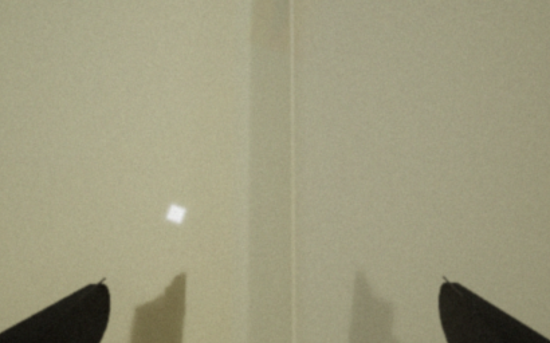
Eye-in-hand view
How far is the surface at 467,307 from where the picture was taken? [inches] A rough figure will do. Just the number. 2
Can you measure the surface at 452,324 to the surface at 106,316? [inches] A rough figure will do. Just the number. 2
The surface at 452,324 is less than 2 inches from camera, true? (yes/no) No.
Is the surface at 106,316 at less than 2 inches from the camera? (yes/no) No.
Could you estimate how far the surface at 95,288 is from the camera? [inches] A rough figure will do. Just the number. 3
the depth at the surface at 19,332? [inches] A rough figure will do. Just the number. 2
